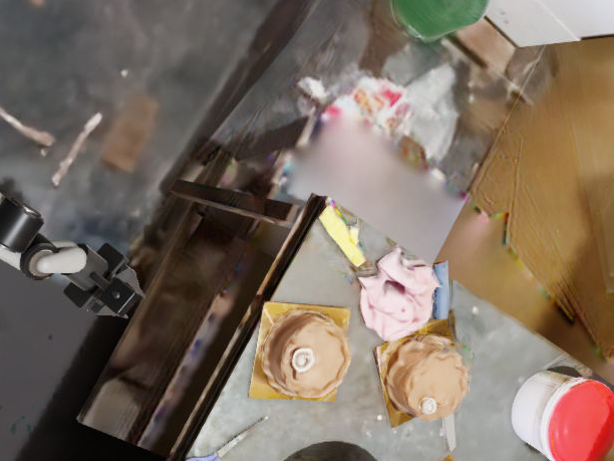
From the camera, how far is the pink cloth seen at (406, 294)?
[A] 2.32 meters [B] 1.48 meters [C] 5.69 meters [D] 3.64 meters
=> [B] 1.48 meters
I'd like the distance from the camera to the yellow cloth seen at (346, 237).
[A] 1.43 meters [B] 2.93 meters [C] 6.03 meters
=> [A] 1.43 meters
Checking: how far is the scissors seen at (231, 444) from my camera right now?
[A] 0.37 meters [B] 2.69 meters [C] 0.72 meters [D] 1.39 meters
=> [D] 1.39 meters
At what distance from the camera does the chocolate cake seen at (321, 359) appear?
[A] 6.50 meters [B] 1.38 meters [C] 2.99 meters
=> [B] 1.38 meters
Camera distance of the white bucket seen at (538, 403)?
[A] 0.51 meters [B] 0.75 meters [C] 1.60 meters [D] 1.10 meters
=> [C] 1.60 meters
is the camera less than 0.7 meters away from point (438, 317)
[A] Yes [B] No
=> [B] No
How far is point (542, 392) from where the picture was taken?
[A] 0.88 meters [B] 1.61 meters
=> [B] 1.61 meters
